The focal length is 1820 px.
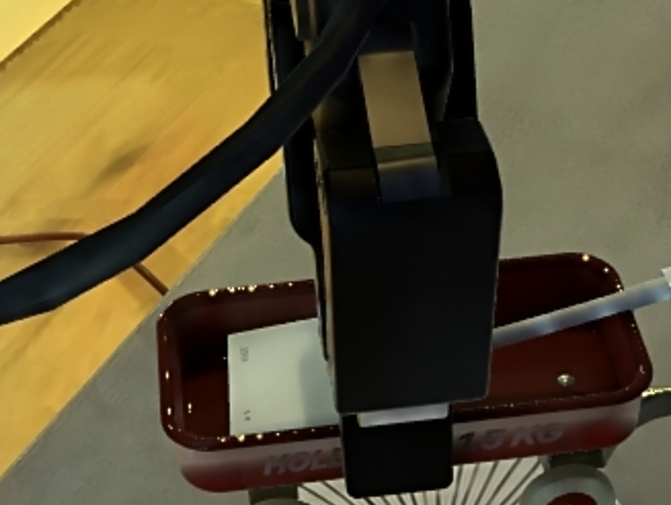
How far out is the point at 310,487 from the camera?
0.469 metres

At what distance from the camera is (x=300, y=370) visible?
383 millimetres

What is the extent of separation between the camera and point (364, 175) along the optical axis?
0.905ft

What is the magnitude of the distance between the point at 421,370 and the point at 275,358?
85mm

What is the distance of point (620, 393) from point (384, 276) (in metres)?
0.098

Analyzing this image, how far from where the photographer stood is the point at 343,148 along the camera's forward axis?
0.928ft

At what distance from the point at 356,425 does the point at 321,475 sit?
0.023 m

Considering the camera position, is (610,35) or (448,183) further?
(610,35)

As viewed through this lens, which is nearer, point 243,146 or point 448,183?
point 243,146

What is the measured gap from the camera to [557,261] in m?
0.401

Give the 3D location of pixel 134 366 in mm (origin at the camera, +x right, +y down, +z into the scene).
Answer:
(-57, 32, 521)

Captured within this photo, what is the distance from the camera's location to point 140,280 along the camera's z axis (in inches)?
69.40

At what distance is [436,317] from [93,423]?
22.7 cm

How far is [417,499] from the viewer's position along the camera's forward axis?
46.3cm

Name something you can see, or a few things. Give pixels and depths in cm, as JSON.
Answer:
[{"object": "red toy wagon", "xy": [561, 376], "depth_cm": 39.3}]

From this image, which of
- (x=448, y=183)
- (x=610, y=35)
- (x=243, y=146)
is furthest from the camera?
(x=610, y=35)

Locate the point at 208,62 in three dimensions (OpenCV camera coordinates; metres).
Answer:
(-0.143, -0.214, 2.066)

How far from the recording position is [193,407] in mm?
392
